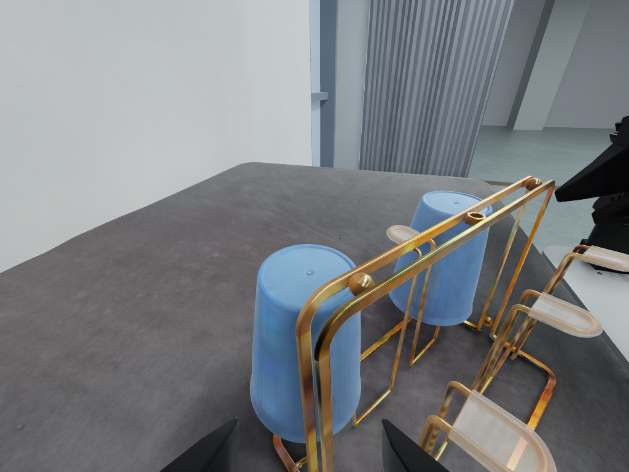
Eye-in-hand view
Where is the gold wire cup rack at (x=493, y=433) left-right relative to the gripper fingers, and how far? Close to 56 mm right.
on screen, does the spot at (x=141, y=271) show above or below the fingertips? In the image, the spot at (x=141, y=271) is above the fingertips.
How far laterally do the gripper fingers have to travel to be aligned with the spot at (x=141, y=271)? Close to 253 mm left.
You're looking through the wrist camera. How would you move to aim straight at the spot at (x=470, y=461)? About 113 mm right and 99 mm down.
